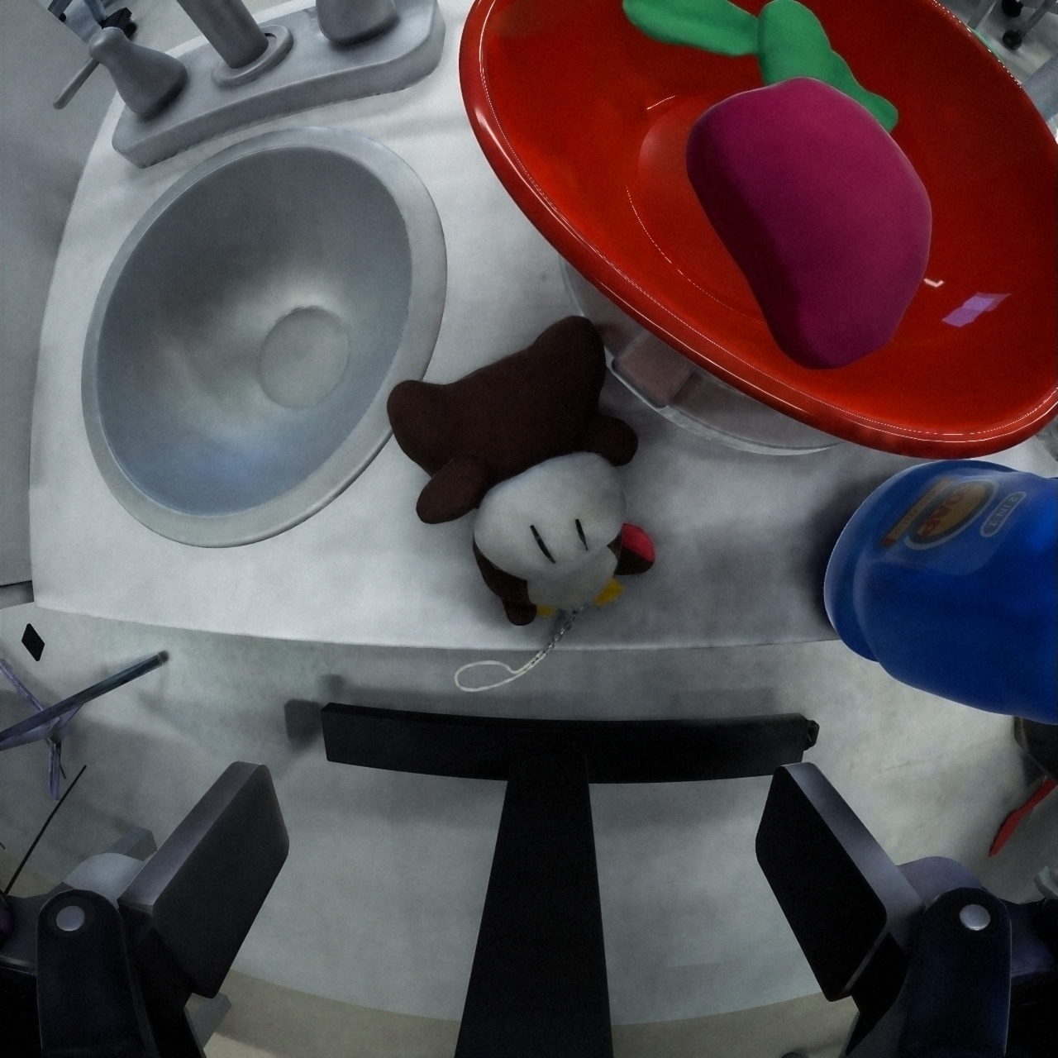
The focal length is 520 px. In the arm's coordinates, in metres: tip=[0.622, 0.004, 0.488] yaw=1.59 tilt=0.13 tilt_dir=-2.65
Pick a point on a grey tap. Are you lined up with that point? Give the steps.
Grey tap: pixel (242, 33)
Going straight down, the gripper lands at: (553, 549)
Offset right in the picture ~ -0.108 m
Offset up in the picture ~ 0.234 m
Picture right, in the arm's axes = (cos(yaw), sin(yaw)) = (cos(1.59), sin(1.59)) = (-0.019, 1.000)
Picture up, in the arm's axes = (-sin(yaw), cos(yaw)) = (-1.000, -0.019)
Move = offset right * picture right + offset up * picture up = -0.108 * (-0.019, 1.000) + 0.234 * (-1.000, -0.019) = (-0.232, -0.112) m
Target = tip + move = (0.622, 0.004) + (-0.232, -0.112) = (0.390, -0.108) m
Distance to move = sqrt((-0.232)**2 + (-0.112)**2) = 0.258 m
Lined up (within 0.02 m)? 0.258 >= 0.02, so no
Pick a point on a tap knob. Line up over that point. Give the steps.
Tap knob: pixel (159, 72)
Going straight down, the gripper lands at: (553, 549)
Offset right in the picture ~ -0.151 m
Offset up in the picture ~ 0.233 m
Picture right, in the arm's axes = (cos(yaw), sin(yaw)) = (cos(1.59), sin(1.59)) = (-0.019, 1.000)
Picture up, in the arm's axes = (-sin(yaw), cos(yaw)) = (-1.000, -0.019)
Move = offset right * picture right + offset up * picture up = -0.151 * (-0.019, 1.000) + 0.233 * (-1.000, -0.019) = (-0.230, -0.155) m
Target = tip + move = (0.622, 0.004) + (-0.230, -0.155) = (0.392, -0.151) m
Distance to move = sqrt((-0.230)**2 + (-0.155)**2) = 0.277 m
Lined up already (within 0.02 m)? 0.277 >= 0.02, so no
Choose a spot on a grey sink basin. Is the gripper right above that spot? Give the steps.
Grey sink basin: pixel (189, 368)
Going straight down, the gripper lands at: (553, 549)
Offset right in the picture ~ -0.163 m
Offset up in the picture ~ 0.117 m
Picture right, in the arm's axes = (cos(yaw), sin(yaw)) = (cos(1.59), sin(1.59)) = (-0.019, 1.000)
Picture up, in the arm's axes = (-sin(yaw), cos(yaw)) = (-1.000, -0.019)
Move = offset right * picture right + offset up * picture up = -0.163 * (-0.019, 1.000) + 0.117 * (-1.000, -0.019) = (-0.114, -0.165) m
Target = tip + move = (0.622, 0.004) + (-0.114, -0.165) = (0.508, -0.161) m
Distance to move = sqrt((-0.114)**2 + (-0.165)**2) = 0.201 m
Lined up (within 0.02 m)? 0.201 >= 0.02, so no
